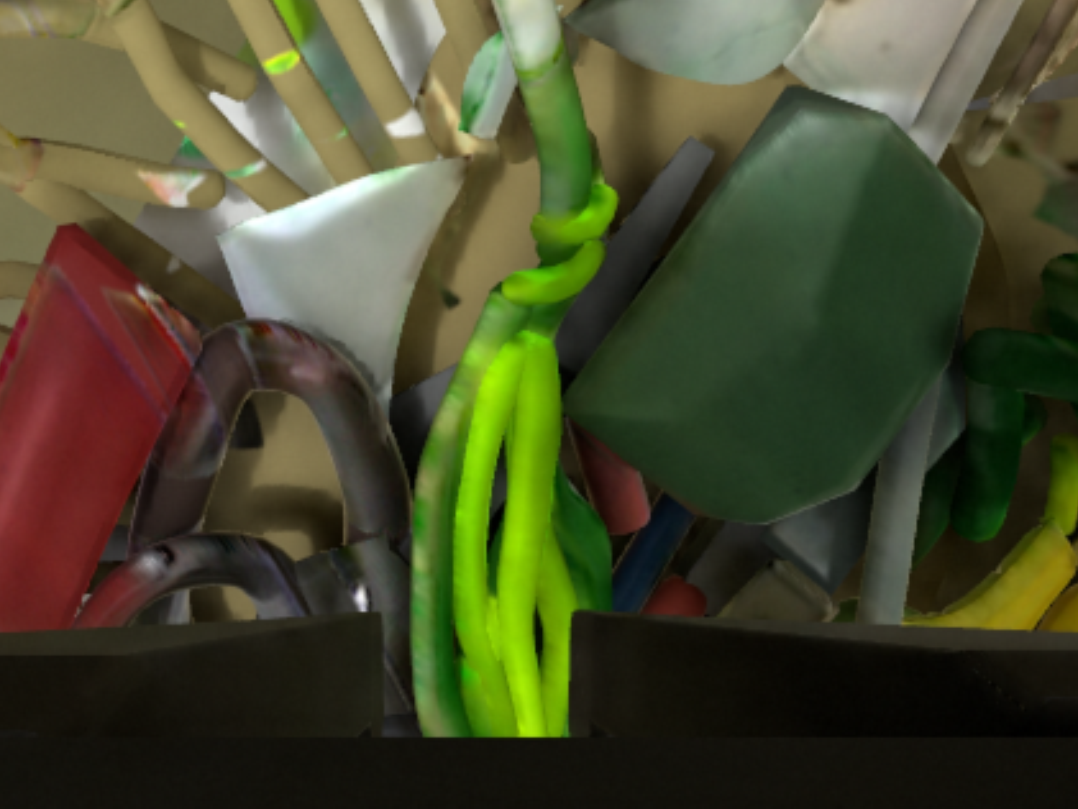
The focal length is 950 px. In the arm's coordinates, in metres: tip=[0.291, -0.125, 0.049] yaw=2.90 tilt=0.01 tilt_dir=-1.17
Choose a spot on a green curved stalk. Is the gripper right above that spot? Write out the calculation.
Green curved stalk: pixel (464, 582)
Where the gripper would land: (468, 521)
Gap right in the image ~ -0.001 m
Gap up in the image ~ -0.012 m
Image right, in the arm's axes = (cos(yaw), sin(yaw)) = (cos(2.90), sin(2.90)) = (-0.971, 0.239)
Image up, in the arm's axes = (-sin(yaw), cos(yaw)) = (-0.239, -0.971)
Move = gap right * image right + gap up * image up = -0.001 * (-0.971, 0.239) + (-0.012) * (-0.239, -0.971) = (0.004, 0.011) m
New position = tip + move = (0.291, -0.125) + (0.004, 0.011) = (0.295, -0.114) m
Distance to move = sqrt(0.004**2 + 0.011**2) = 0.012 m
Lined up (within 0.02 m)? 0.012 < 0.02, so yes
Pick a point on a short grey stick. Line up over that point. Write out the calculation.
Short grey stick: pixel (948, 85)
Where the gripper would land: (468, 521)
Gap right in the image ~ 0.081 m
Gap up in the image ~ 0.072 m
Image right, in the arm's axes = (cos(yaw), sin(yaw)) = (cos(2.90), sin(2.90)) = (-0.971, 0.239)
Image up, in the arm's axes = (-sin(yaw), cos(yaw)) = (-0.239, -0.971)
Move = gap right * image right + gap up * image up = 0.081 * (-0.971, 0.239) + 0.072 * (-0.239, -0.971) = (-0.096, -0.051) m
New position = tip + move = (0.291, -0.125) + (-0.096, -0.051) = (0.195, -0.176) m
Distance to move = sqrt((-0.096)**2 + (-0.051)**2) = 0.109 m
Lined up before moving (within 0.02 m)? 0.109 >= 0.02, so no
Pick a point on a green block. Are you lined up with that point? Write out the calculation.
Green block: pixel (805, 382)
Where the gripper would land: (468, 521)
Gap right in the image ~ 0.049 m
Gap up in the image ~ 0.026 m
Image right, in the arm's axes = (cos(yaw), sin(yaw)) = (cos(2.90), sin(2.90)) = (-0.971, 0.239)
Image up, in the arm's axes = (-sin(yaw), cos(yaw)) = (-0.239, -0.971)
Move = gap right * image right + gap up * image up = 0.049 * (-0.971, 0.239) + 0.026 * (-0.239, -0.971) = (-0.054, -0.014) m
New position = tip + move = (0.291, -0.125) + (-0.054, -0.014) = (0.237, -0.139) m
Distance to move = sqrt((-0.054)**2 + (-0.014)**2) = 0.056 m
Lined up (within 0.02 m)? 0.056 >= 0.02, so no
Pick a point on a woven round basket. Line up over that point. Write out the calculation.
Woven round basket: pixel (451, 218)
Where the gripper would land: (468, 521)
Gap right in the image ~ -0.003 m
Gap up in the image ~ 0.051 m
Image right, in the arm's axes = (cos(yaw), sin(yaw)) = (cos(2.90), sin(2.90)) = (-0.971, 0.239)
Image up, in the arm's axes = (-sin(yaw), cos(yaw)) = (-0.239, -0.971)
Move = gap right * image right + gap up * image up = -0.003 * (-0.971, 0.239) + 0.051 * (-0.239, -0.971) = (-0.009, -0.050) m
New position = tip + move = (0.291, -0.125) + (-0.009, -0.050) = (0.282, -0.175) m
Distance to move = sqrt((-0.009)**2 + (-0.050)**2) = 0.051 m
Lined up before moving (within 0.02 m)? 0.051 >= 0.02, so no
